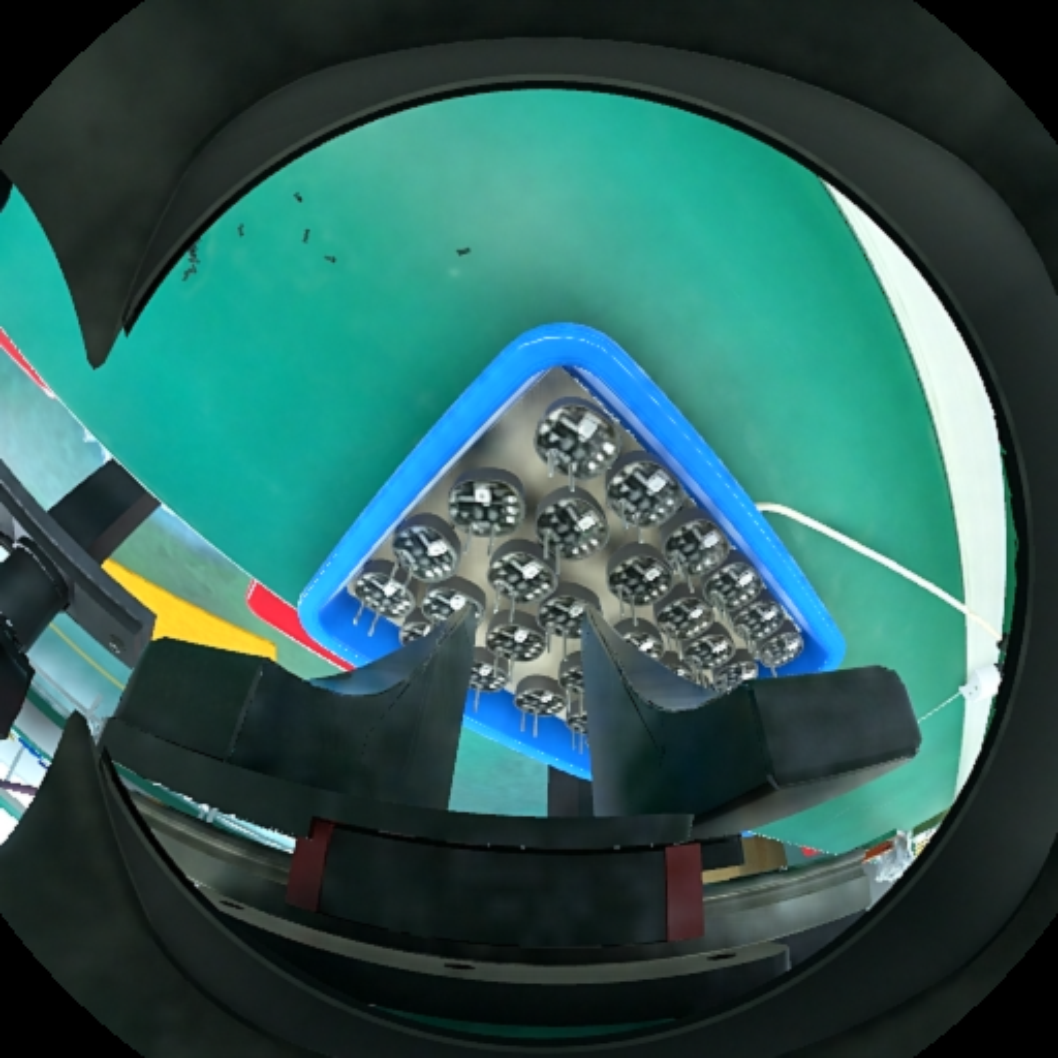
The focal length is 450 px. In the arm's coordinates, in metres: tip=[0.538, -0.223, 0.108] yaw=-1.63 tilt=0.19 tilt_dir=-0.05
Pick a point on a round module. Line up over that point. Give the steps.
Round module: at (709, 645)
Going straight down, the gripper lands at: (532, 533)
Error right in the picture ≈ 0.084 m
Error up in the picture ≈ -0.055 m
Picture right, in the arm's axes = (cos(yaw), sin(yaw)) = (cos(-1.63), sin(-1.63)) = (-0.059, -0.998)
Picture up, in the arm's axes = (-sin(yaw), cos(yaw)) = (0.998, -0.059)
Move = error right × picture right + error up × picture up = 0.084 × (-0.059, -0.998) + (-0.055) × (0.998, -0.059) = (-0.060, -0.081) m
Target = tip + move = (0.538, -0.223) + (-0.060, -0.081) = (0.478, -0.304) m
Distance to move = √((-0.060)² + (-0.081)²) = 0.101 m
Lined up before moving (within 0.02 m)? 0.101 ≥ 0.02, so no
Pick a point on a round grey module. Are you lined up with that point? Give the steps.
Round grey module: at (546, 691)
Going straight down, the gripper lands at: (532, 533)
Error right in the picture ≈ 0.008 m
Error up in the picture ≈ -0.091 m
Picture right, in the arm's axes = (cos(yaw), sin(yaw)) = (cos(-1.63), sin(-1.63)) = (-0.059, -0.998)
Picture up, in the arm's axes = (-sin(yaw), cos(yaw)) = (0.998, -0.059)
Move = error right × picture right + error up × picture up = 0.008 × (-0.059, -0.998) + (-0.091) × (0.998, -0.059) = (-0.091, -0.003) m
Target = tip + move = (0.538, -0.223) + (-0.091, -0.003) = (0.447, -0.226) m
Distance to move = √((-0.091)² + (-0.003)²) = 0.091 m
Lined up (within 0.02 m)? 0.091 ≥ 0.02, so no
